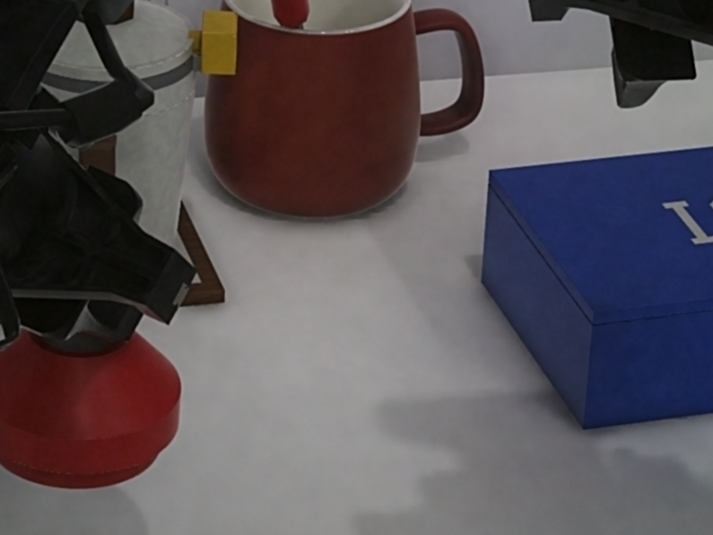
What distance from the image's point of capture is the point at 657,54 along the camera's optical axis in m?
0.96

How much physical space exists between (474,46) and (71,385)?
37.9cm

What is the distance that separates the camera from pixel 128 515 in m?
1.16

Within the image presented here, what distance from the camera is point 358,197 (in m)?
1.36

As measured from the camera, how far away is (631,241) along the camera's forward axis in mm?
1250

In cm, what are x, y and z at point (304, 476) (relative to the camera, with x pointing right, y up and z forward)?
(-1.9, -7.7, 119.0)

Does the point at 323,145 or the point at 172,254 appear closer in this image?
the point at 172,254

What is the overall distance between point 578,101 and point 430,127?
104mm

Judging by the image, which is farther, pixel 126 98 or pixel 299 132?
pixel 299 132

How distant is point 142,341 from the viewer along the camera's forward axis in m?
1.09

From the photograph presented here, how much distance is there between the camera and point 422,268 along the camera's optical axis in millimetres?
1332

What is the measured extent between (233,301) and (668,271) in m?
0.18

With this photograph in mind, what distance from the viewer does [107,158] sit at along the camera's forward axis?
122.6cm

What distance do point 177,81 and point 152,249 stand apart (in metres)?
0.29

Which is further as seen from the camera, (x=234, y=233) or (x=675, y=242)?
(x=234, y=233)

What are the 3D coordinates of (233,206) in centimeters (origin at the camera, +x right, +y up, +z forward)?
(-5.2, 2.6, 137.3)

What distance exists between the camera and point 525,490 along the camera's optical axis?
3.897ft
